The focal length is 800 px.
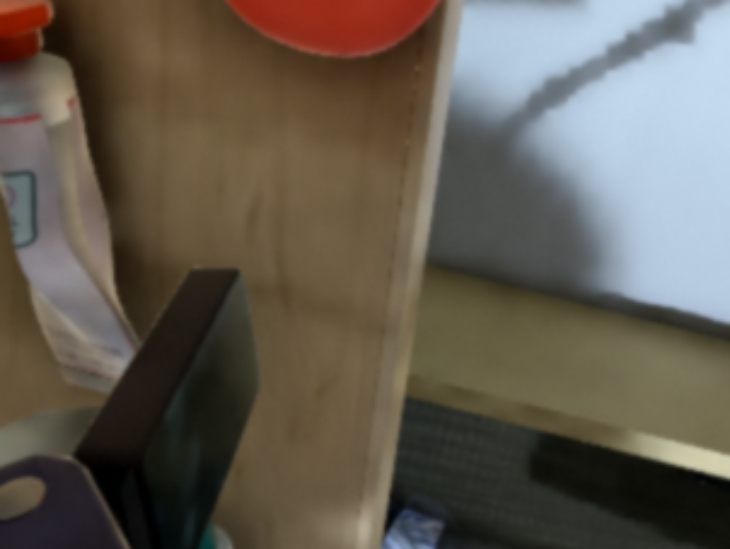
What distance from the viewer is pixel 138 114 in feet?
0.473

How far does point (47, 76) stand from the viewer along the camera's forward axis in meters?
0.131

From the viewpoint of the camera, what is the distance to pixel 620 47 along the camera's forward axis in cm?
31.5

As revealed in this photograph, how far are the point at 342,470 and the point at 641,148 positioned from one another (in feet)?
0.731

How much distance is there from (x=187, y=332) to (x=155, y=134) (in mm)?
56

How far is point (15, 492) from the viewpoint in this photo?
0.255 ft

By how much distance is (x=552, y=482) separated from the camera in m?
1.197

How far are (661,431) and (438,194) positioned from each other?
0.143 metres

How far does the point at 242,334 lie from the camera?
0.116 metres

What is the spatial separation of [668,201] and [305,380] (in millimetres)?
237

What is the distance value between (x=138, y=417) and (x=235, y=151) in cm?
6.4

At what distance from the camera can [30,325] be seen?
177 millimetres

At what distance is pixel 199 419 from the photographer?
0.330 feet

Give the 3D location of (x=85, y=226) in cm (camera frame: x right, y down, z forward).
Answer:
(-4.7, -0.9, 14.8)

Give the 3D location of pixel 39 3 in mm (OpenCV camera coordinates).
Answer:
(-49, -42, 127)

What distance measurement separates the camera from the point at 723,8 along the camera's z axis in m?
0.295

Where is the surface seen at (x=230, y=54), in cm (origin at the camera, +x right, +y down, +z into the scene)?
(-2.2, -3.7, 13.3)

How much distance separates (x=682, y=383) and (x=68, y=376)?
25.9 cm
